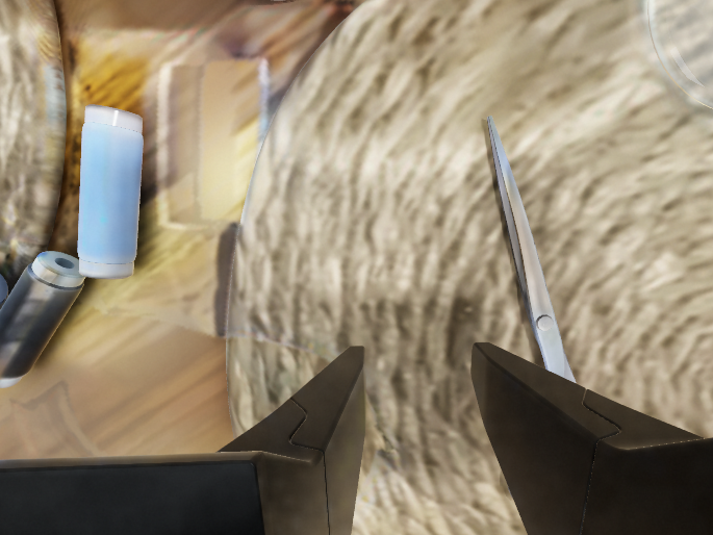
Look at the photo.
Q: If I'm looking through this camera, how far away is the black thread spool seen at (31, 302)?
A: Around 14.4 cm.
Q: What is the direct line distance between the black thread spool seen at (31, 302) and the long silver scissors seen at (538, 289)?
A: Around 16.9 cm.
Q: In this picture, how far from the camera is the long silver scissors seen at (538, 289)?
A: Around 12.6 cm.
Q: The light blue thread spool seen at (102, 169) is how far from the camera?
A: Around 13.5 cm.
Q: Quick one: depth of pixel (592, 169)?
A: Around 12.4 cm.
